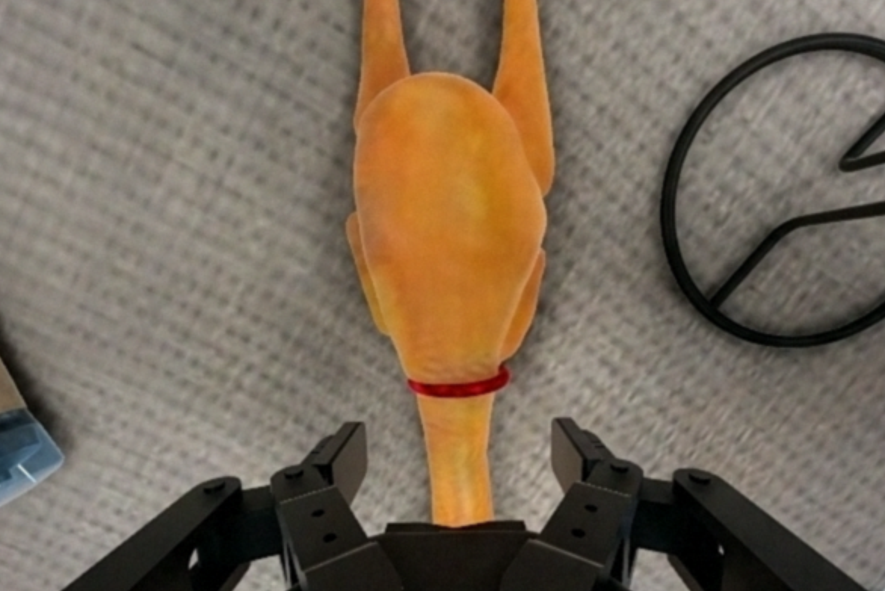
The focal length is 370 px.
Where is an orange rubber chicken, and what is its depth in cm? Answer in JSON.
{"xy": [452, 257], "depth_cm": 11.5}
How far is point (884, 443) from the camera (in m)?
0.183
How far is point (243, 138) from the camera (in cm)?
16.1
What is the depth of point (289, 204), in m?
0.166
